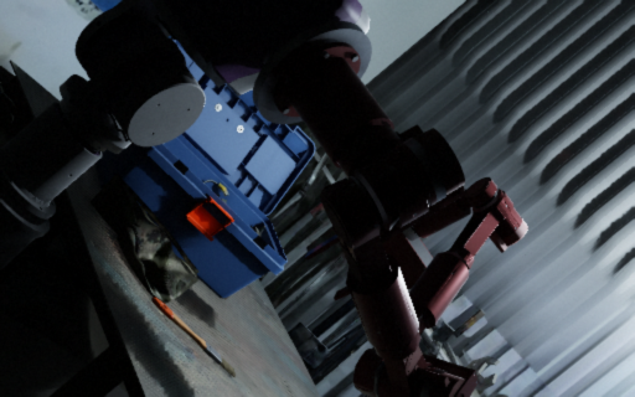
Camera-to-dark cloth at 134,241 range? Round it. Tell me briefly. The depth is 2.7 meters.
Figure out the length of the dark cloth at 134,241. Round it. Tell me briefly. I'd put the dark cloth at 134,241 at 0.2 meters.
